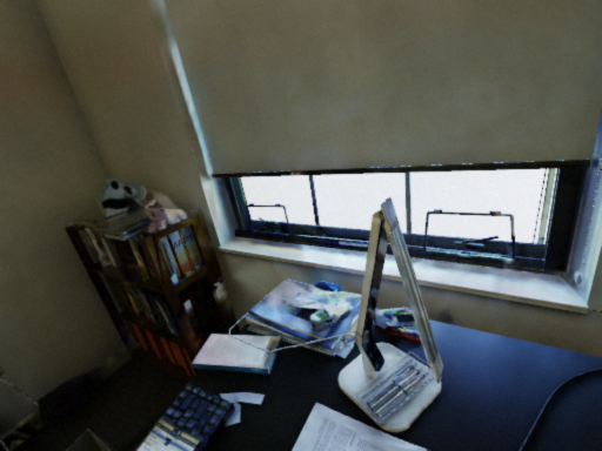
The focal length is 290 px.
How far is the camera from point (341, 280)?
106.1 cm

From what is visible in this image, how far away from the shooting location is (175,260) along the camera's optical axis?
1264 millimetres

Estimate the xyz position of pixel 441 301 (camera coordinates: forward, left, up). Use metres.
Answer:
(0.880, -0.429, -0.231)

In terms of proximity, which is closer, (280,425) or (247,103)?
(280,425)

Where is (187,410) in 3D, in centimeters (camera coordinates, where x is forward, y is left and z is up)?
(60.4, 23.8, -38.8)

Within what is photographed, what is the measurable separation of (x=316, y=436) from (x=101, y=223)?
116.2 cm

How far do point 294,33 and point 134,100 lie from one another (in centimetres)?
84.4

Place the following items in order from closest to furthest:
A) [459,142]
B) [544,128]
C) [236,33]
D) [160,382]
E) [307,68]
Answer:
[544,128], [459,142], [307,68], [236,33], [160,382]

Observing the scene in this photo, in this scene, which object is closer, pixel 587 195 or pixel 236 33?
pixel 587 195

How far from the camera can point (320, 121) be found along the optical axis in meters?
0.93

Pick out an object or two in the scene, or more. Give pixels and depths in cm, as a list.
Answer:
- toy panda [107,192]: 128.5 cm
- keyboard [206,423]: 58.4 cm
- white desk lamp [408,418]: 54.9 cm
- book [128,230]: 110.7 cm
- paper slip [259,397]: 65.1 cm

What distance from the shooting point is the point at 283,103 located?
970 mm

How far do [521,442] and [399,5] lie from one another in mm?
935

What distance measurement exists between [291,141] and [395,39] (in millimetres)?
434

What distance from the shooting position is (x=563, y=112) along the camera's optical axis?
0.62 meters

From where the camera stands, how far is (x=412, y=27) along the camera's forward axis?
2.290 feet

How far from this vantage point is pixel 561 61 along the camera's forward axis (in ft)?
1.93

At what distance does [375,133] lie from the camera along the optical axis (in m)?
0.85
